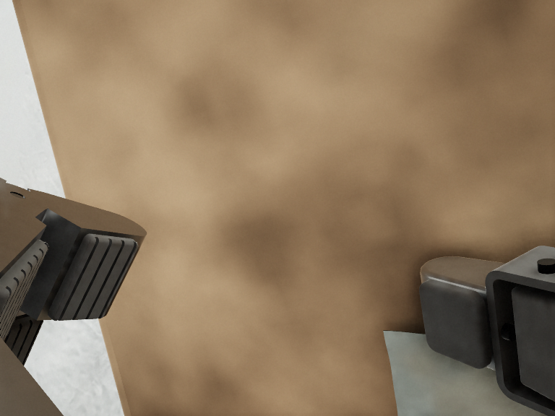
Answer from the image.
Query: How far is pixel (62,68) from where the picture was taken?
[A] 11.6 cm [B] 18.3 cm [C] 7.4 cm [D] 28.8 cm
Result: [B] 18.3 cm
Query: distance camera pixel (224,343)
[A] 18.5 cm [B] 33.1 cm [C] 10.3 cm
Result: [A] 18.5 cm
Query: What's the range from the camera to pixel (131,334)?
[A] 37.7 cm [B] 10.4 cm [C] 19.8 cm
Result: [C] 19.8 cm
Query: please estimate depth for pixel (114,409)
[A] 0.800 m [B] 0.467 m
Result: [B] 0.467 m
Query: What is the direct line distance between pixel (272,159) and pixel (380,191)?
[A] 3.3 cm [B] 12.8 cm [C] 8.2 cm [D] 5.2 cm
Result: [A] 3.3 cm
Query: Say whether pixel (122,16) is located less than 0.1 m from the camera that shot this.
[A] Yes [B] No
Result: [B] No
